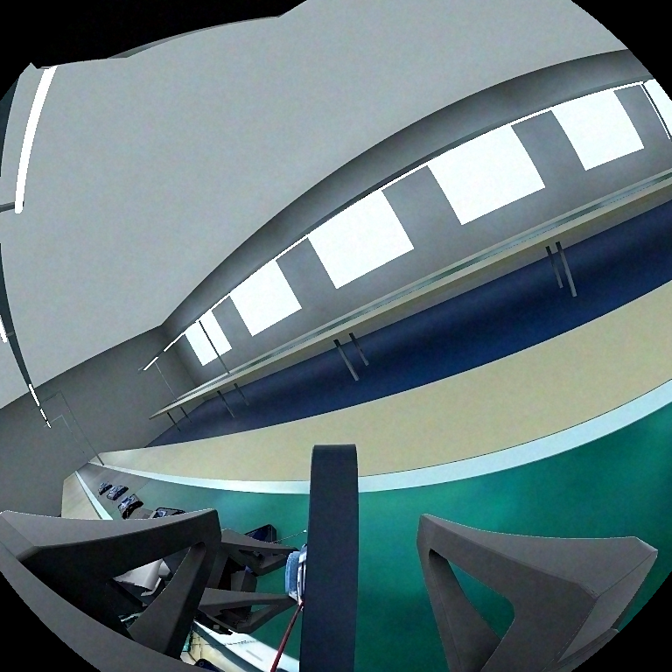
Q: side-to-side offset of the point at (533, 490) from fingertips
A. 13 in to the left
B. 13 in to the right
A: B
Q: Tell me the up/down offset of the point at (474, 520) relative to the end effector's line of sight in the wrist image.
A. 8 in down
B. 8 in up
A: A
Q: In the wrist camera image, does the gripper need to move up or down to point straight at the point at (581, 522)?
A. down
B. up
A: A
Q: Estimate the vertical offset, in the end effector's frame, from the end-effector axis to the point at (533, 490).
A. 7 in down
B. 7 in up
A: A
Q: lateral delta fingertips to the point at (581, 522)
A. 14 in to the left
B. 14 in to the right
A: B
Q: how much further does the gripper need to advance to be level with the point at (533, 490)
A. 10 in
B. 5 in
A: A
